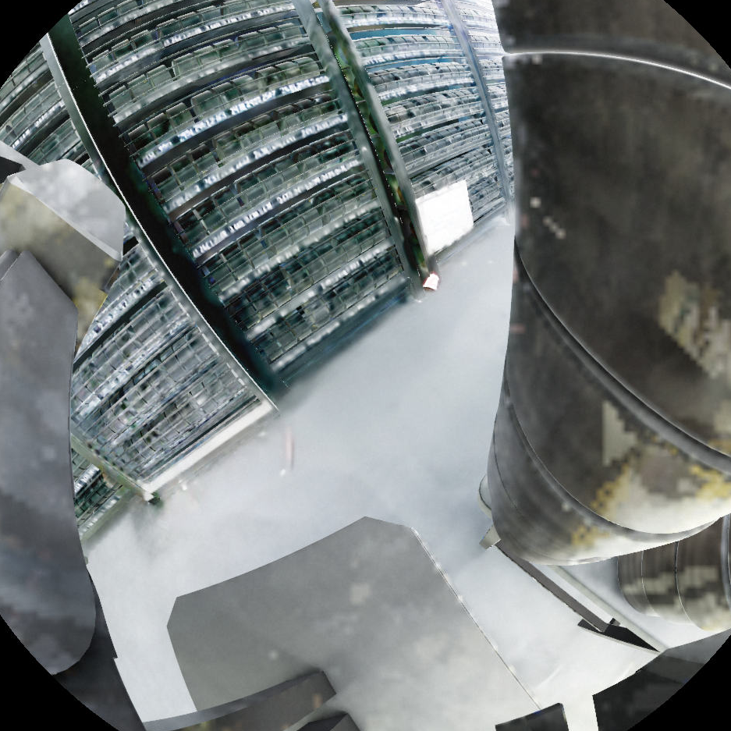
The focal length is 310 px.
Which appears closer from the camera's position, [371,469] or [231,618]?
[231,618]

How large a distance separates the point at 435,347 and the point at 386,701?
965 millimetres

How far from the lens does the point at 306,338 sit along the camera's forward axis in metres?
1.055

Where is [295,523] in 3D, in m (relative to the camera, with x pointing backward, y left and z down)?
(-0.784, 0.195, 0.440)

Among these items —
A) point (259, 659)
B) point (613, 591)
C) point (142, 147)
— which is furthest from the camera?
point (142, 147)

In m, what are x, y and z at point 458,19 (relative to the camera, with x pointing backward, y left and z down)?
(-0.685, -0.377, -1.431)

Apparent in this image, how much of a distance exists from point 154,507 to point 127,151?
115.5cm

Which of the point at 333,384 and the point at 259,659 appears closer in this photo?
the point at 259,659

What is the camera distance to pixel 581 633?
0.403m

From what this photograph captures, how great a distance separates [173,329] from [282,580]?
0.659 metres

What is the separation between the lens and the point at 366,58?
2.125 feet

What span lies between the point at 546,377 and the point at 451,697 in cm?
56.7

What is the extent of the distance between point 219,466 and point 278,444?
0.240 m

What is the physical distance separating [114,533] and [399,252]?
1600 mm

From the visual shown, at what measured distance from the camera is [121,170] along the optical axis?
49.6cm

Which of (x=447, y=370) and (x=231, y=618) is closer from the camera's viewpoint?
(x=231, y=618)

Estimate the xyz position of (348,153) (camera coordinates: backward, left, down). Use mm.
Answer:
(-768, 53, -615)

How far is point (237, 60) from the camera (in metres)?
0.486

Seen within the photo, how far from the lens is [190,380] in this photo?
2.707 ft

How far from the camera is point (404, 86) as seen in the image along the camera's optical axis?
76.7 cm

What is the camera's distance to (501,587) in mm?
549

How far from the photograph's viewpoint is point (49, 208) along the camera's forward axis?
0.243 ft

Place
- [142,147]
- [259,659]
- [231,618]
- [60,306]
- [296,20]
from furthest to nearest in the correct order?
1. [296,20]
2. [142,147]
3. [231,618]
4. [259,659]
5. [60,306]
